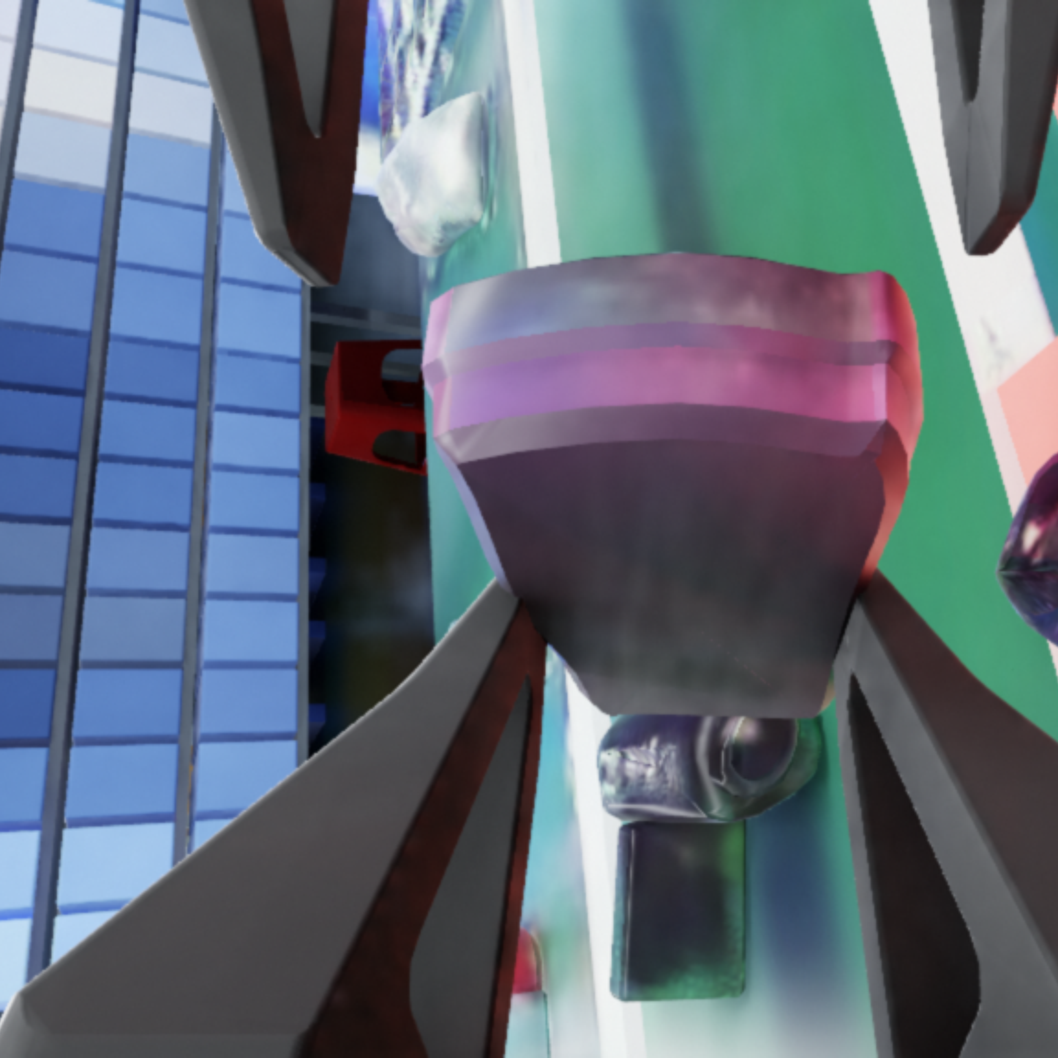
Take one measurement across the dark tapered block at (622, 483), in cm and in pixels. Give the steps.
Actual span ~ 4.0 cm
Endpoints: (453, 481), (907, 487)
Span in the image = sqrt((907 - 453)**2 + (487 - 481)**2) = 454 px
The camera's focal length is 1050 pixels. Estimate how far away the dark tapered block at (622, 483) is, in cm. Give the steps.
Distance from the camera = focal length * actual span / span in the image = 1050 * 4.0 / 454 = 9.3 cm
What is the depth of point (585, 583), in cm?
11.1
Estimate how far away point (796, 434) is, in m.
0.09
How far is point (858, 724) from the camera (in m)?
0.12
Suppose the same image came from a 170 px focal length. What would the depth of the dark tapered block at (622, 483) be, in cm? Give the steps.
Distance from the camera = focal length * actual span / span in the image = 170 * 4.0 / 454 = 1.5 cm
